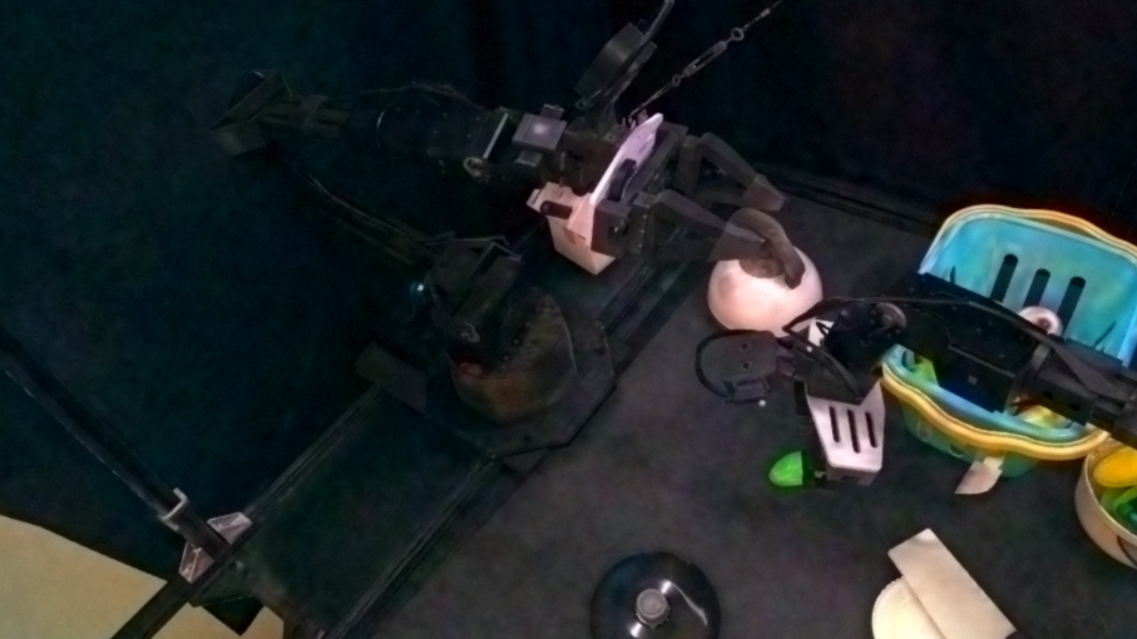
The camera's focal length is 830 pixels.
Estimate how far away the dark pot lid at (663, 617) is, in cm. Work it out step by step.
Physical size: about 11.3 cm
Opposite edges: (589, 617), (720, 617)
Apparent size = 720 - 589 = 131 px
Distance from the camera = focal length * physical size / apparent size = 830 * 11.3 / 131 = 71.6 cm
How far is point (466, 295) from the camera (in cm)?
92.9
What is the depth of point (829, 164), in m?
1.032
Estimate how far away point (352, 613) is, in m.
0.756
